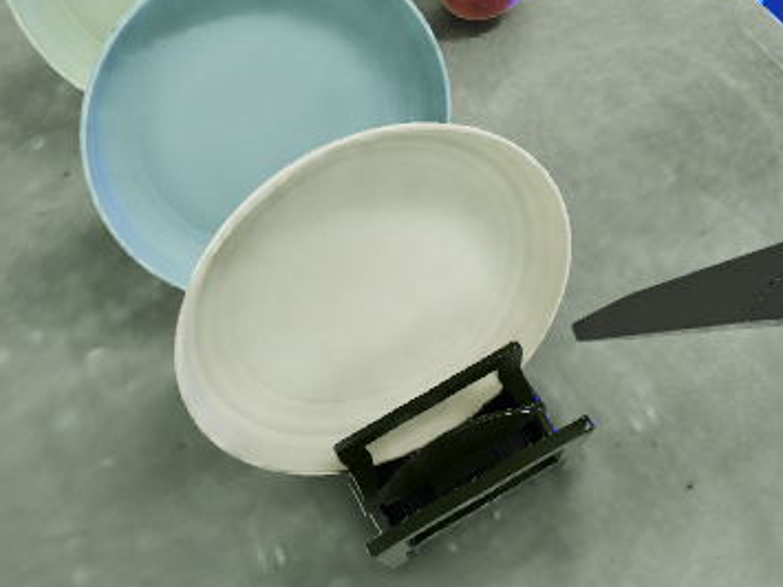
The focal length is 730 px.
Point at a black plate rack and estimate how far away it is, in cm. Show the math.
Location: (481, 453)
Edges: (361, 507), (542, 400)
Span in the image = sqrt((542 - 361)^2 + (507 - 400)^2) = 210 px
True span: about 11.2 cm
Depth = focal length * true span / span in the image = 730 * 11.2 / 210 = 38.9 cm
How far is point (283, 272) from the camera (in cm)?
32.8
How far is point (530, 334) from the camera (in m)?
0.400
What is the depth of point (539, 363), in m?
0.433
